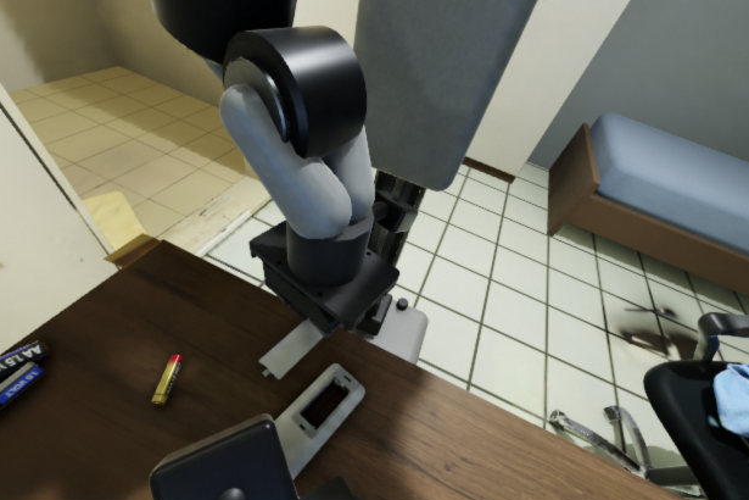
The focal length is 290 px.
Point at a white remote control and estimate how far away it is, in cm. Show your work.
Pixel: (300, 442)
Opposite edges: (292, 402), (330, 435)
Size in the image = sqrt((330 - 292)**2 + (435 - 402)**2) = 50 px
True size ~ 4.5 cm
Depth = focal length * true size / size in the image = 290 * 4.5 / 50 = 26.1 cm
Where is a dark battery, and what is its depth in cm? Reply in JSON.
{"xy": [10, 359], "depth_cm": 24.6}
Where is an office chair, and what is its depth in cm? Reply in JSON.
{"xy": [694, 418], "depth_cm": 68.0}
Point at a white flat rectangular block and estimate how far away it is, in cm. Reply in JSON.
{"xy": [302, 335], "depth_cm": 28.8}
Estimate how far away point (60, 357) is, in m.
0.27
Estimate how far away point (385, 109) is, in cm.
35.7
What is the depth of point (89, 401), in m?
0.25
